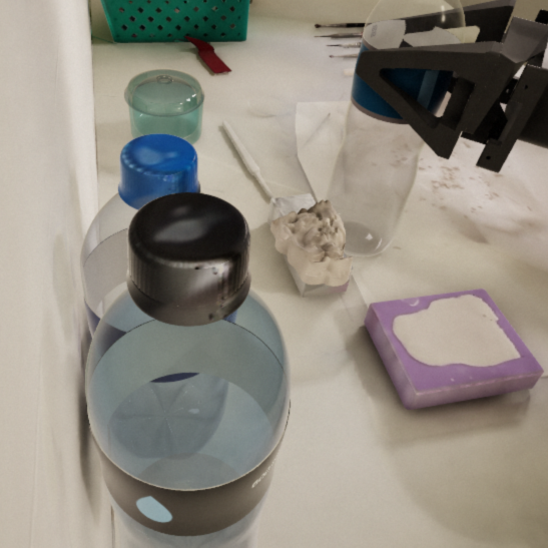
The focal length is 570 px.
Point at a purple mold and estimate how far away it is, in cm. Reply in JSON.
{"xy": [456, 379], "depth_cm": 35.2}
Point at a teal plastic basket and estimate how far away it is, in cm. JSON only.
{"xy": [112, 0], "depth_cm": 69.3}
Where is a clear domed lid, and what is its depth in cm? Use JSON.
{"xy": [187, 91], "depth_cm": 53.5}
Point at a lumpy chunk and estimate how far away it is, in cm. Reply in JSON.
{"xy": [303, 234], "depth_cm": 41.6}
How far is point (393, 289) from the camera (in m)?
0.435
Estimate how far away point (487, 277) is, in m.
0.449
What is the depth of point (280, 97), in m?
0.645
